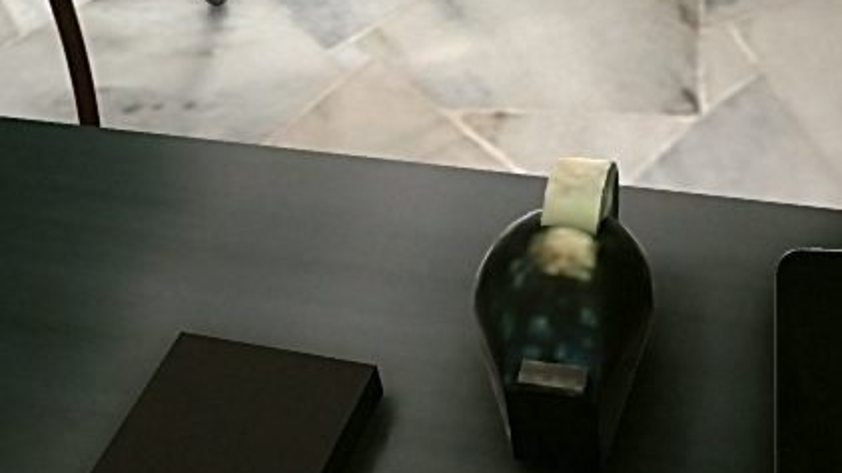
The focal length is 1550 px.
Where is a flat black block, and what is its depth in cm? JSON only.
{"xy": [228, 420], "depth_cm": 60.5}
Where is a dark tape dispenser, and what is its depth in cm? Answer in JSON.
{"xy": [531, 282], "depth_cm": 57.6}
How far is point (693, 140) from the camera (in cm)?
148.9
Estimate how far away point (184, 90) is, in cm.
160.9
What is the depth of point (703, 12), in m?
1.593
